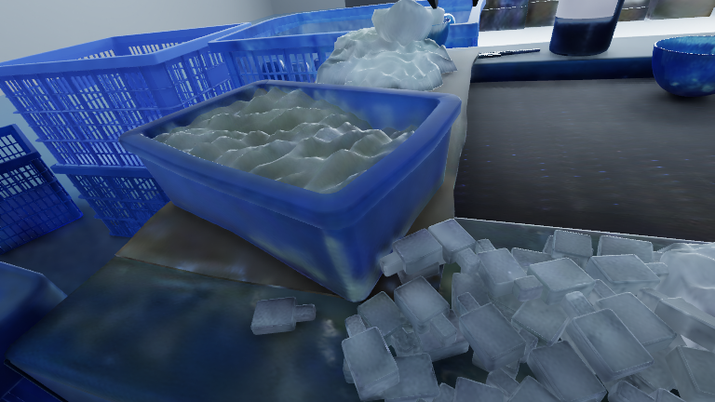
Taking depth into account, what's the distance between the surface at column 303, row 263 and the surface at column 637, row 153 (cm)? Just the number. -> 34.6
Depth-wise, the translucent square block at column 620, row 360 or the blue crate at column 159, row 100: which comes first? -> translucent square block
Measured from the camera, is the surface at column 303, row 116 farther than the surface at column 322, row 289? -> yes
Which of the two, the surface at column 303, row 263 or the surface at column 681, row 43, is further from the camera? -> surface at column 681, row 43
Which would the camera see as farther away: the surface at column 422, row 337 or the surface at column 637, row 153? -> surface at column 637, row 153
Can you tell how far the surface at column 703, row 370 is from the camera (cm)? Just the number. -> 11.0
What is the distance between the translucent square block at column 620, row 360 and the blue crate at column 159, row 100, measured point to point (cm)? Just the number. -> 125.6
